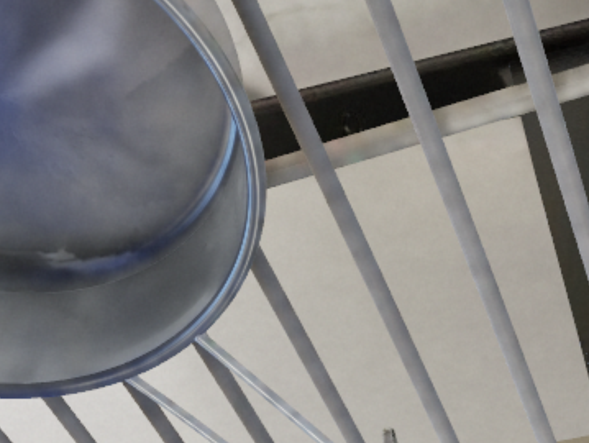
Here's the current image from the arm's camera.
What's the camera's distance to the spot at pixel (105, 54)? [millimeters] 164 mm.
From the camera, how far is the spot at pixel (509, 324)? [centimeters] Looks like 20.3 cm.
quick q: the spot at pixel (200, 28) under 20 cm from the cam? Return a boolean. true
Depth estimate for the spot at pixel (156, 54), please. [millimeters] Roughly 164 mm.
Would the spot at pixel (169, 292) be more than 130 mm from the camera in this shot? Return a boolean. true
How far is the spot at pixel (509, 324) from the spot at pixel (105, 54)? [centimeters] They're about 9.7 cm apart.
